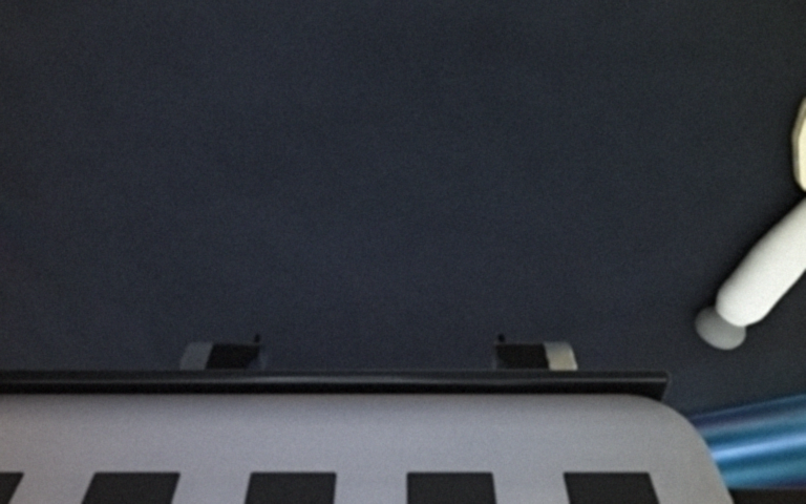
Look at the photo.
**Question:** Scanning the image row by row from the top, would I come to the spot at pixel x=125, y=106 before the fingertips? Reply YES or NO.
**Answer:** YES

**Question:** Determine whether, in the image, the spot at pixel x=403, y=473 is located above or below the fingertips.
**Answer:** below

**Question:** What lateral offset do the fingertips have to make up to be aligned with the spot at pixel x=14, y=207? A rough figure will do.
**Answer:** 0.17m to the left

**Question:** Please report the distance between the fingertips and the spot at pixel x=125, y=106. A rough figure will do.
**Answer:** 0.18m

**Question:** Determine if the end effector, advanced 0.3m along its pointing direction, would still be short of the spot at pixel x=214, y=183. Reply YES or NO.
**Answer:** NO

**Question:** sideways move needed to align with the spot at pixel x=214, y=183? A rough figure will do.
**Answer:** 0.08m to the left

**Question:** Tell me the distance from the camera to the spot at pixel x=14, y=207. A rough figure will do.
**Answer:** 0.29m

